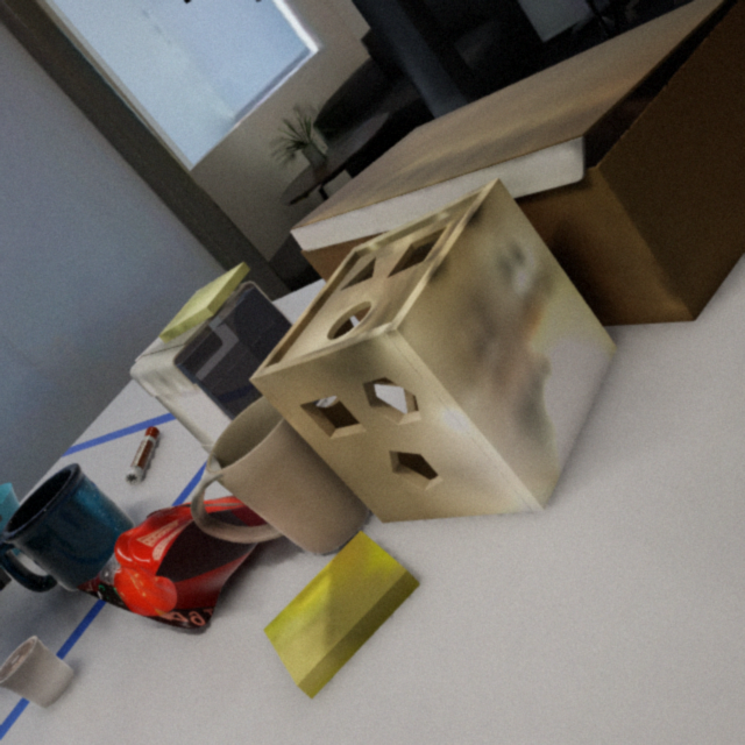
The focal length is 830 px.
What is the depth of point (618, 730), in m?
0.336
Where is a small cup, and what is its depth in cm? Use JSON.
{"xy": [26, 668], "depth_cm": 68.0}
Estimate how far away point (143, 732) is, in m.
0.570
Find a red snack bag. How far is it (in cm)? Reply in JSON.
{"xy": [187, 583], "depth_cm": 60.2}
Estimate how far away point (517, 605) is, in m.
0.429
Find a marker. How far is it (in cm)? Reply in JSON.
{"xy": [148, 441], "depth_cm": 107.8}
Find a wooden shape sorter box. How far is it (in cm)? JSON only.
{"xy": [530, 361], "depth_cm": 48.9}
